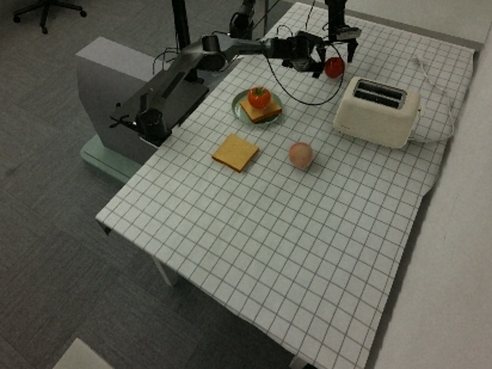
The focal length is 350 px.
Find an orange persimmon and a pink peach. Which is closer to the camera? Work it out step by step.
Orange persimmon: pixel (263, 98), depth ≈ 118.2 cm
Pink peach: pixel (296, 155), depth ≈ 106.6 cm
Comparison: 106.6 < 118.2
Answer: pink peach
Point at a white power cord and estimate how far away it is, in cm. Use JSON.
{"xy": [418, 59], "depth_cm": 136.1}
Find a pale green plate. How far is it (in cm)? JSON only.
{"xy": [245, 121], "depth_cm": 123.8}
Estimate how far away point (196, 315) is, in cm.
156.7
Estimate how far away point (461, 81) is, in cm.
130.9
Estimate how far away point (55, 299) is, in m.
1.641
